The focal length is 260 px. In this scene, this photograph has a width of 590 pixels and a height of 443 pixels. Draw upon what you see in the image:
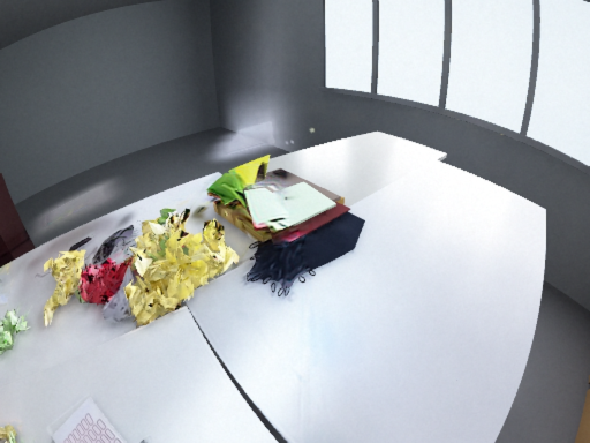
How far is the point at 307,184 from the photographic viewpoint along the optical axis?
2.572 feet

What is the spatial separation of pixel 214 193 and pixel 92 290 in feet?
1.451

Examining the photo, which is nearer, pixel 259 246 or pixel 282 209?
pixel 259 246

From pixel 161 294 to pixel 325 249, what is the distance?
370 mm

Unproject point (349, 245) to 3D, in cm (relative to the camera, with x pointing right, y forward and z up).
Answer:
(12.9, 59.7, -5.6)

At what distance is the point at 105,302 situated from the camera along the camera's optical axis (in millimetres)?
453

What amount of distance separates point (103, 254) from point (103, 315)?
0.238 m

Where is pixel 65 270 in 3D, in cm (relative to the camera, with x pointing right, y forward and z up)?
(-63.9, 50.3, -13.6)

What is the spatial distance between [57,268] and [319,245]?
28.94 inches

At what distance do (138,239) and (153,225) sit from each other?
0.077 meters

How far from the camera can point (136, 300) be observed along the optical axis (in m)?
0.440

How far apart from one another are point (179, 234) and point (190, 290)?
124mm

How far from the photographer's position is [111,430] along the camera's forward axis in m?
0.229

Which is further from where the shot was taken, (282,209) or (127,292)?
(282,209)

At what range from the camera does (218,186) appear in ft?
2.515

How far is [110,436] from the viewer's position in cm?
22.1

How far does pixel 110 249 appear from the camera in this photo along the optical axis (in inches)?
23.61

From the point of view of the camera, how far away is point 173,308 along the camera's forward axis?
44.9cm

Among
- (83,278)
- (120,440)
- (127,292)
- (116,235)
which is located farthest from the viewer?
(116,235)

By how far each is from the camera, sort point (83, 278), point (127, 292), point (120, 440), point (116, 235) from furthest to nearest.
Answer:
1. point (116, 235)
2. point (83, 278)
3. point (127, 292)
4. point (120, 440)

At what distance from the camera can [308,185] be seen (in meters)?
0.778

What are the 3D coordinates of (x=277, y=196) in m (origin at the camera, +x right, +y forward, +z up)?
(-0.050, 0.722, 0.070)

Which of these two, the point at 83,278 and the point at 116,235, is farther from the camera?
the point at 116,235
